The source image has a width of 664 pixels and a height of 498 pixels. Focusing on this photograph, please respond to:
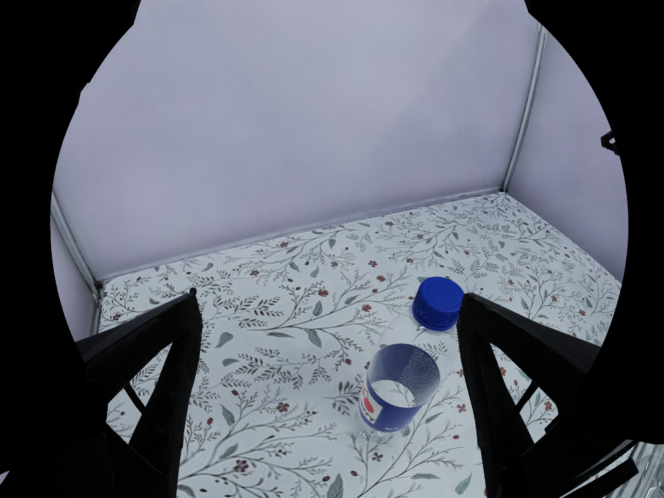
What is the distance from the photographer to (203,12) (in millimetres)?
311

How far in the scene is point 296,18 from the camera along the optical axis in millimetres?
376

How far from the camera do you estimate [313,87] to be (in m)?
0.465

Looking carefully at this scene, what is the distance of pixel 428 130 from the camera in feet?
2.067

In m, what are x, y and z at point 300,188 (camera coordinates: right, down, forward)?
(-0.062, -0.120, 0.580)

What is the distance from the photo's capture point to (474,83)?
1.955 feet

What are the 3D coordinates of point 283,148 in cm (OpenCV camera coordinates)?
(-8.8, -18.3, 51.2)

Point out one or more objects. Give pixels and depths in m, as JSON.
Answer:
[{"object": "clear bottle", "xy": [399, 356], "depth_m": 0.177}, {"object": "blue bottle cap", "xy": [441, 299], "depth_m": 0.158}]

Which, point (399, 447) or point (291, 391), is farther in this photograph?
point (291, 391)

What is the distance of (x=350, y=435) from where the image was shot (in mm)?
298

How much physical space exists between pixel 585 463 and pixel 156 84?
53.2 centimetres

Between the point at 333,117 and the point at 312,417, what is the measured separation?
0.490m

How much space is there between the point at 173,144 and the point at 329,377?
42.5 cm

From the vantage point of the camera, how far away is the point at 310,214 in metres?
0.628

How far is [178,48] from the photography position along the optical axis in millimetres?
330

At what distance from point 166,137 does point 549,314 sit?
0.741m

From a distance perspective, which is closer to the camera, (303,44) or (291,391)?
(291,391)

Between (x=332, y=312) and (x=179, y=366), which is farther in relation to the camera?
(x=332, y=312)
